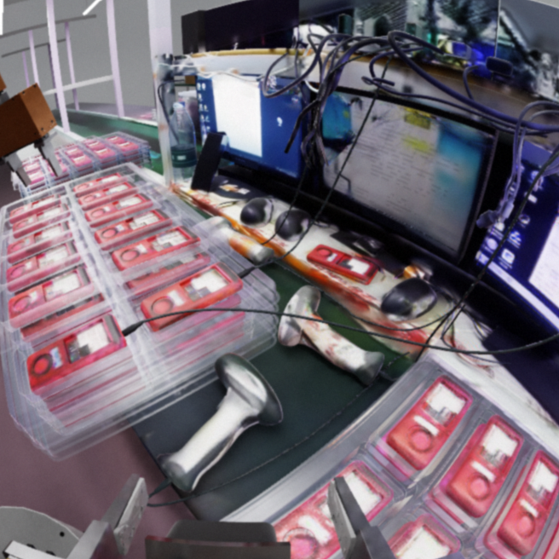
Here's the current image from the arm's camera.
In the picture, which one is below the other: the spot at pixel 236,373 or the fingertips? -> The fingertips appear below the spot at pixel 236,373 in the picture.
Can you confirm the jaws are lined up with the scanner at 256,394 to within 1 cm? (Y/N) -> N.
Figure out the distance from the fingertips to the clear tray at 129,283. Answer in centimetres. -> Around 27.0 cm, I'd say.
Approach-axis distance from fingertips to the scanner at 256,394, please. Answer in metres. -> Roughly 0.171 m.
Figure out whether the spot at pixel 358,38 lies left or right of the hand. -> Right!
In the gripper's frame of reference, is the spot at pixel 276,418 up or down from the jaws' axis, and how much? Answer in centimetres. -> The TCP, moving up or down in the end effector's frame to center on the spot at pixel 276,418, needs to go 4.5 cm down.
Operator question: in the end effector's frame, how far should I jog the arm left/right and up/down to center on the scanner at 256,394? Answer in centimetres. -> It's 1.3 cm right and 2.1 cm down in the gripper's frame.
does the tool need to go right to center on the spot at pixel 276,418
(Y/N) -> Y.
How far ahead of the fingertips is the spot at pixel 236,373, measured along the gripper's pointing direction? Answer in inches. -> 7.6 in in the pointing direction.
